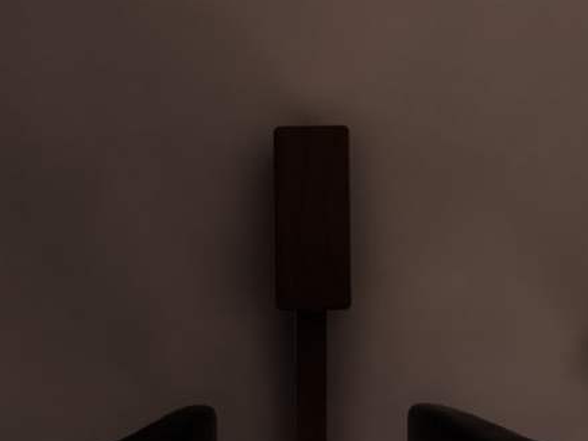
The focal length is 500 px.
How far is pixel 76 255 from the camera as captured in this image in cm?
11.0

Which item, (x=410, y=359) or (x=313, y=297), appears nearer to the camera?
(x=313, y=297)

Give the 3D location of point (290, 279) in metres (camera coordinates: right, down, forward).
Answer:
(-0.001, 0.011, 0.091)

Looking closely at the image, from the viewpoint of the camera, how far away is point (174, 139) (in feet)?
0.36

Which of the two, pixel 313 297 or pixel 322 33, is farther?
pixel 322 33

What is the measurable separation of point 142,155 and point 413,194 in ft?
0.20

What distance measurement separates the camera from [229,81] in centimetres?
11.2

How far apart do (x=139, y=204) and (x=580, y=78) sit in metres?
0.10

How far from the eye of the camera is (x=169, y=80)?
111mm

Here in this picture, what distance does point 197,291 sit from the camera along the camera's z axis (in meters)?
0.11

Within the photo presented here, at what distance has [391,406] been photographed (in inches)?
4.36

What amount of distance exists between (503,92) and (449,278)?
0.04 metres

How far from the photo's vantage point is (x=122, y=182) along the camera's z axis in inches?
4.34

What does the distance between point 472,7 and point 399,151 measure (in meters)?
0.04

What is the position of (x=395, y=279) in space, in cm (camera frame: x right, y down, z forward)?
(2.3, 1.3, 11.2)

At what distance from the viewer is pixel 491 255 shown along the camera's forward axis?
0.369ft

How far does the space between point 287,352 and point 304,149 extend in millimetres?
47

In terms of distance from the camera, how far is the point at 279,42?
0.11 meters

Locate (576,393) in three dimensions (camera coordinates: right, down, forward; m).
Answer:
(0.063, 0.038, 0.112)

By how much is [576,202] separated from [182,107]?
0.295 ft

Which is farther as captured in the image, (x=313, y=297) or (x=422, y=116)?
(x=422, y=116)
